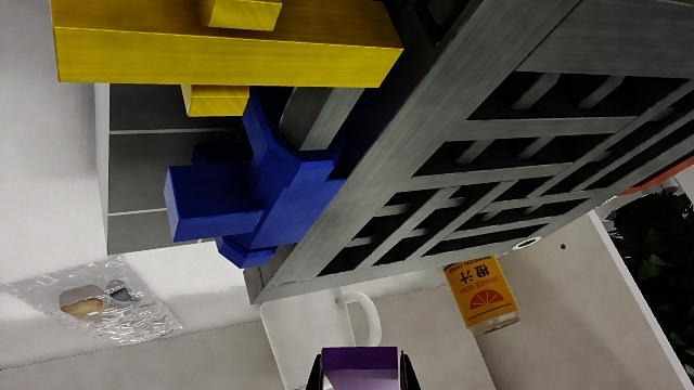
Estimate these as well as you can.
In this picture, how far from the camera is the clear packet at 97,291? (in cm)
roughly 31.0 cm
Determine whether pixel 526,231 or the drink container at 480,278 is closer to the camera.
pixel 526,231
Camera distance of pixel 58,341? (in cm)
roughly 40.7 cm
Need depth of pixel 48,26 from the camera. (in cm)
roughly 14.3 cm
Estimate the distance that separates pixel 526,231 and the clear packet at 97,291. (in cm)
roughly 25.6 cm
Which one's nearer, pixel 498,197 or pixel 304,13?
pixel 304,13
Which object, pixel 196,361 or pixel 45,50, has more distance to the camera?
pixel 196,361
